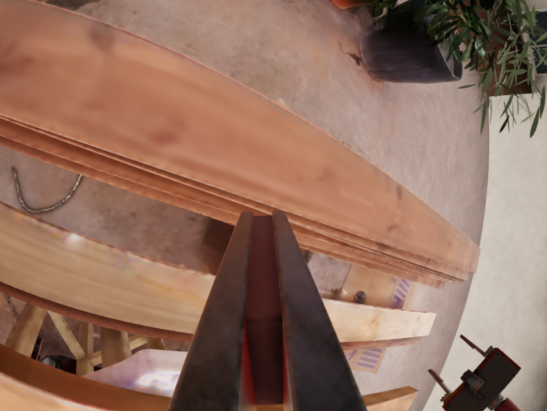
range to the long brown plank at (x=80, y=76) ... 12.0cm
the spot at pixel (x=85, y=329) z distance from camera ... 61.1cm
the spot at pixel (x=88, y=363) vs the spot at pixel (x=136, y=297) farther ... the spot at pixel (x=88, y=363)
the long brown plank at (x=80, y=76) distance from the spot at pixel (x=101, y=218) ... 71.2cm
